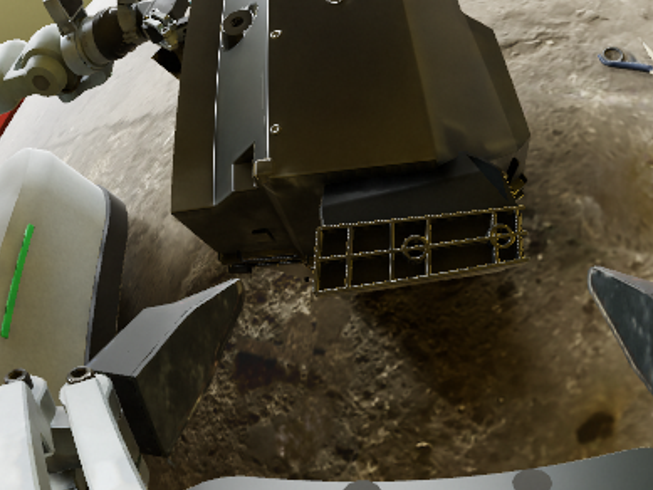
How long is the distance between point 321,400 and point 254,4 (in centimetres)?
35.4

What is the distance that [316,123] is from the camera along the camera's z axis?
0.204 metres

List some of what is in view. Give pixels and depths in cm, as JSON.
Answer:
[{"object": "dark angular cover", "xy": [355, 81], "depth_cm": 20.8}]

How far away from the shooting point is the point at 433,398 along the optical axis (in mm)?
377

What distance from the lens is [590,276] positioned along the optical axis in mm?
116

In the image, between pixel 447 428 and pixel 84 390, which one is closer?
pixel 84 390

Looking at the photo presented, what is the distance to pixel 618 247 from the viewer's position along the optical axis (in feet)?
1.103

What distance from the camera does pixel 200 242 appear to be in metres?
0.648

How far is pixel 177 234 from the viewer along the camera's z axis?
2.269 feet

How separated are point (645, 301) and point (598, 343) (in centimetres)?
28.4

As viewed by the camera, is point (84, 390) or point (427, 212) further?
point (427, 212)

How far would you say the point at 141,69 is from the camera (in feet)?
3.869

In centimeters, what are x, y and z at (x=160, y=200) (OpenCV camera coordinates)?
(-29.4, -7.1, 76.7)

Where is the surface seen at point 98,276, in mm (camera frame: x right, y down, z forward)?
(-328, 52, 603)

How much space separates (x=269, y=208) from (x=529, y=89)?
0.367m

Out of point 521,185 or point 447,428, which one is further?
point 447,428

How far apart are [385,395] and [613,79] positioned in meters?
0.404

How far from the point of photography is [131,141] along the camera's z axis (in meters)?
0.963
